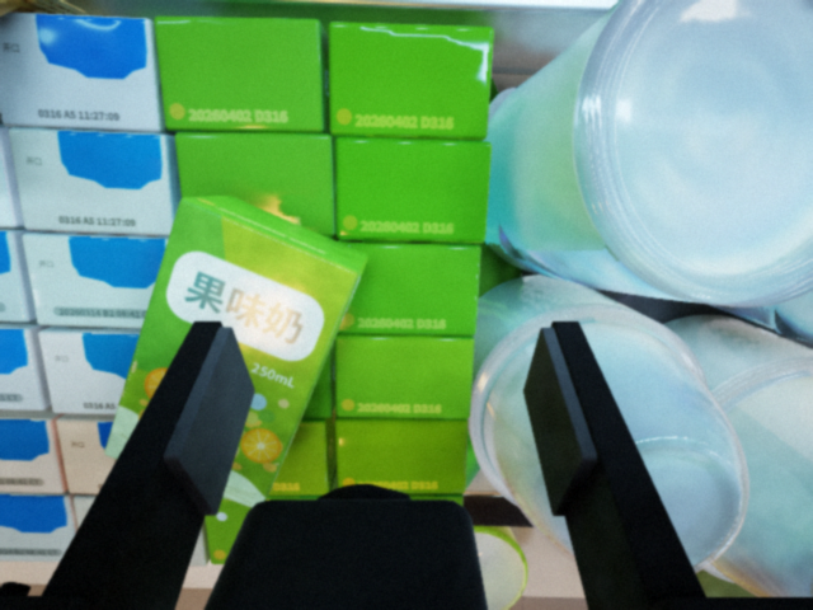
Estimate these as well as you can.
How far forward along the gripper's pointing direction does the white milk carton located at (70, 200) sit relative to the gripper's fingertips? -> 9.0cm
Is the green drink carton located at (426, 197) to the gripper's left or to its right? -> right
Where's the spot at pixel (51, 319) relative to the claw, left or right? -> left
